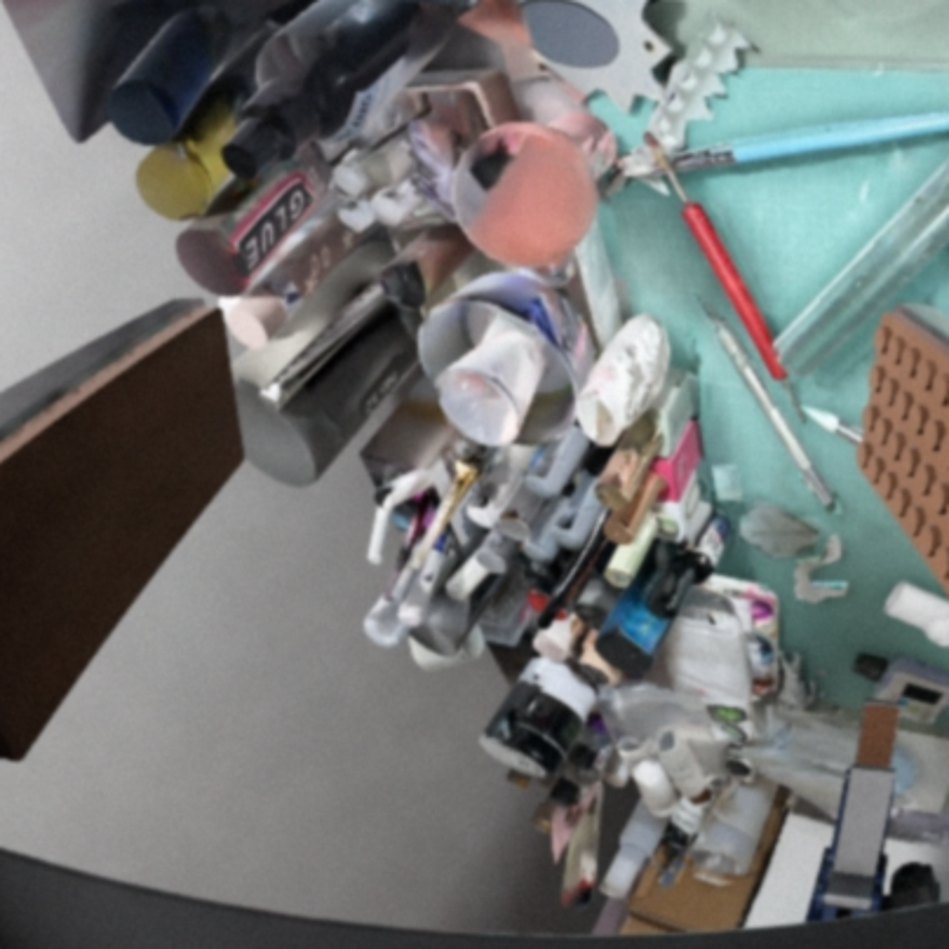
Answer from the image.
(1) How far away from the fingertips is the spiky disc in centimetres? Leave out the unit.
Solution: 22.5
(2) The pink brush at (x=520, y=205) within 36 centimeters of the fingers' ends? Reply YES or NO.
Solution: YES
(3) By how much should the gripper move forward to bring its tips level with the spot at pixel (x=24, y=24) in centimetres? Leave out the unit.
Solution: 18.8
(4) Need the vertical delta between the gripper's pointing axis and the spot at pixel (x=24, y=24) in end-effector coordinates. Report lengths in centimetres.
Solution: up: 9.0
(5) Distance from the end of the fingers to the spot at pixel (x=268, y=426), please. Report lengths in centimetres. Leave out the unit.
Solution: 28.3
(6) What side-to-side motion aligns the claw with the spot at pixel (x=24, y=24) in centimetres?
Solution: left: 22.0
